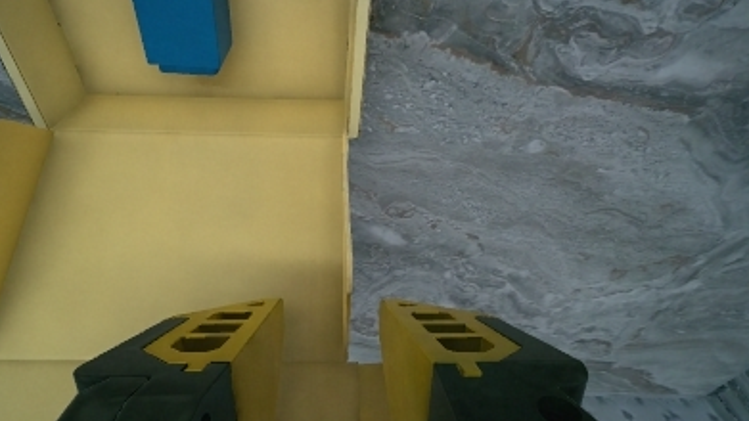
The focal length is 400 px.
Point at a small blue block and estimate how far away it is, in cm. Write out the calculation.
Pixel: (173, 27)
Opposite edges: (136, 16), (229, 7)
Apparent span = √((229 − 136)² + (16 − 7)²) = 93 px
Actual span ≈ 4.0 cm
Depth = focal length × actual span ÷ apparent span = 400 × 4.0 ÷ 93 = 17.2 cm
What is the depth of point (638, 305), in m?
0.360
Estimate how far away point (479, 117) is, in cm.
23.2
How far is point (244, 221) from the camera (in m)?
0.172
